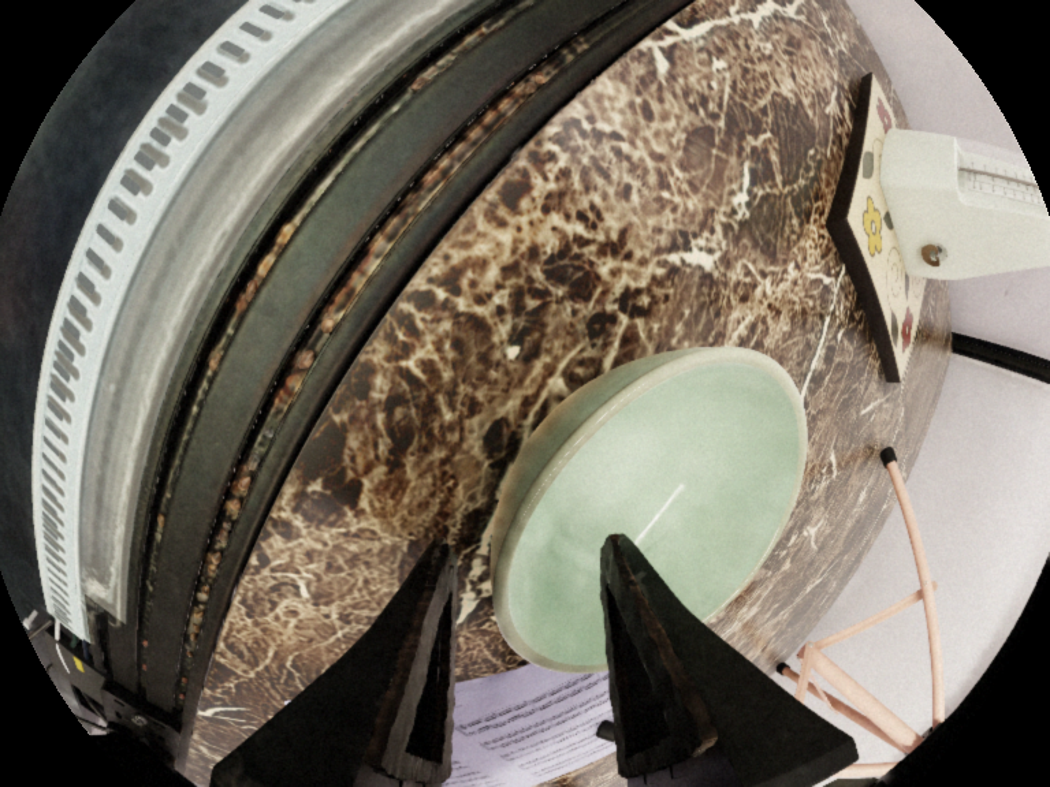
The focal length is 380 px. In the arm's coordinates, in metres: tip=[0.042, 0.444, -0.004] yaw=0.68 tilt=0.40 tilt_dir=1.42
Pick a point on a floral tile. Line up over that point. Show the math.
Floral tile: pixel (848, 217)
Spot straight below the gripper: (513, 514)
Error right in the picture ≈ 0.209 m
Error up in the picture ≈ 0.125 m
Picture right, in the arm's axes = (cos(yaw), sin(yaw)) = (cos(0.68), sin(0.68)) = (0.778, 0.629)
Picture up, in the arm's axes = (-sin(yaw), cos(yaw)) = (-0.629, 0.778)
Move = error right × picture right + error up × picture up = 0.209 × (0.778, 0.629) + 0.125 × (-0.629, 0.778) = (0.084, 0.229) m
Goal = tip + move = (0.042, 0.444) + (0.084, 0.229) = (0.126, 0.673) m
Distance to move = √(0.084² + 0.229²) = 0.244 m
Already lined up (within 0.02 m)? 0.244 ≥ 0.02, so no
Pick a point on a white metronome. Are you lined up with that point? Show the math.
White metronome: pixel (927, 242)
Spot straight below the gripper: (513, 514)
Error right in the picture ≈ 0.321 m
Error up in the picture ≈ 0.134 m
Picture right, in the arm's axes = (cos(yaw), sin(yaw)) = (cos(0.68), sin(0.68)) = (0.778, 0.629)
Picture up, in the arm's axes = (-sin(yaw), cos(yaw)) = (-0.629, 0.778)
Move = error right × picture right + error up × picture up = 0.321 × (0.778, 0.629) + 0.134 × (-0.629, 0.778) = (0.165, 0.306) m
Goal = tip + move = (0.042, 0.444) + (0.165, 0.306) = (0.207, 0.750) m
Distance to move = √(0.165² + 0.306²) = 0.348 m
Lined up (within 0.02 m)? 0.348 ≥ 0.02, so no
